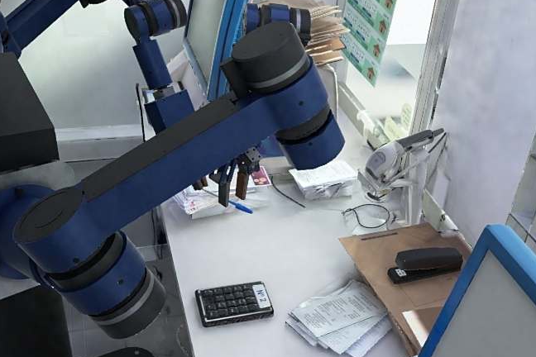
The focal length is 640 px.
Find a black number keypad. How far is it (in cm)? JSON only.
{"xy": [252, 305], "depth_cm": 123.5}
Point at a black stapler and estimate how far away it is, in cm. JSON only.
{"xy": [418, 266], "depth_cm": 123.8}
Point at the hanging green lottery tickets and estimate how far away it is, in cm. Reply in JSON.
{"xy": [373, 2], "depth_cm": 170.2}
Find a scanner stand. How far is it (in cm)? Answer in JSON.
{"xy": [409, 202], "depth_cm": 150.5}
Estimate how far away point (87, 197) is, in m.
0.65
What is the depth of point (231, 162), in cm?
113.2
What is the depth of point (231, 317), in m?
1.21
